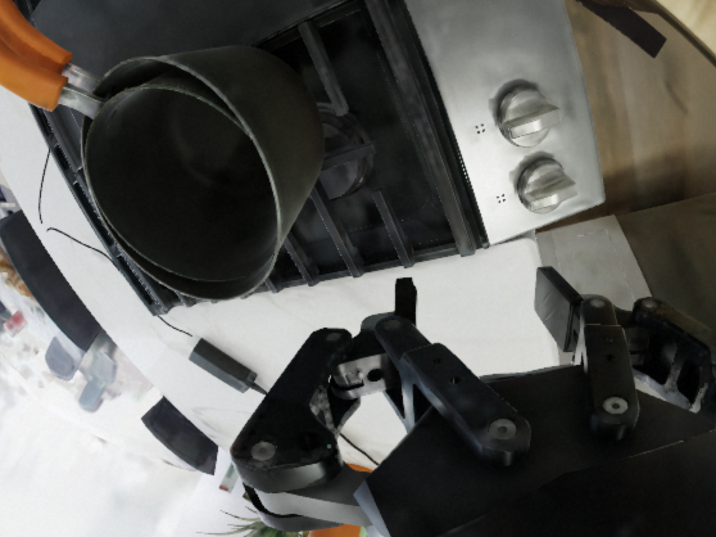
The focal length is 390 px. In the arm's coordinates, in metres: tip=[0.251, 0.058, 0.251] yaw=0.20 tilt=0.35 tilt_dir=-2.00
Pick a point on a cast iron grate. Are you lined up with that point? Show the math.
Cast iron grate: pixel (460, 225)
Where the gripper would land: (479, 136)
Gap right in the picture ≈ -0.015 m
Gap up in the picture ≈ -0.078 m
Picture right, in the arm's axes = (cos(yaw), sin(yaw)) = (cos(0.20), sin(0.20)) = (0.980, 0.199)
Picture up, in the arm's axes = (-sin(yaw), cos(yaw)) = (-0.199, 0.980)
Move = gap right × picture right + gap up × picture up = -0.015 × (0.980, 0.199) + (-0.078) × (-0.199, 0.980) = (0.001, -0.079) m
Goal = tip + move = (0.251, 0.058) + (0.001, -0.079) = (0.252, -0.021) m
Length of the move = √(0.001² + (-0.079)²) = 0.079 m
Lined up (within 0.02 m)? 0.079 ≥ 0.02, so no
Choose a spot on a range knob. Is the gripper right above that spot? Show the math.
Range knob: pixel (524, 130)
Where the gripper would land: (479, 136)
Gap right in the picture ≈ 0.036 m
Gap up in the picture ≈ 0.017 m
Picture right, in the arm's axes = (cos(yaw), sin(yaw)) = (cos(0.20), sin(0.20)) = (0.980, 0.199)
Picture up, in the arm's axes = (-sin(yaw), cos(yaw)) = (-0.199, 0.980)
Move = gap right × picture right + gap up × picture up = 0.036 × (0.980, 0.199) + 0.017 × (-0.199, 0.980) = (0.032, 0.024) m
Goal = tip + move = (0.251, 0.058) + (0.032, 0.024) = (0.283, 0.082) m
Length of the move = √(0.032² + 0.024²) = 0.040 m
Lined up (within 0.02 m)? 0.040 ≥ 0.02, so no
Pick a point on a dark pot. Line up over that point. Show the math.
Dark pot: pixel (252, 82)
Where the gripper would land: (479, 136)
Gap right in the picture ≈ -0.144 m
Gap up in the picture ≈ 0.077 m
Picture right, in the arm's axes = (cos(yaw), sin(yaw)) = (cos(0.20), sin(0.20)) = (0.980, 0.199)
Picture up, in the arm's axes = (-sin(yaw), cos(yaw)) = (-0.199, 0.980)
Move = gap right × picture right + gap up × picture up = -0.144 × (0.980, 0.199) + 0.077 × (-0.199, 0.980) = (-0.156, 0.047) m
Goal = tip + move = (0.251, 0.058) + (-0.156, 0.047) = (0.095, 0.105) m
Length of the move = √((-0.156)² + 0.047²) = 0.163 m
Already lined up (within 0.02 m)? 0.163 ≥ 0.02, so no
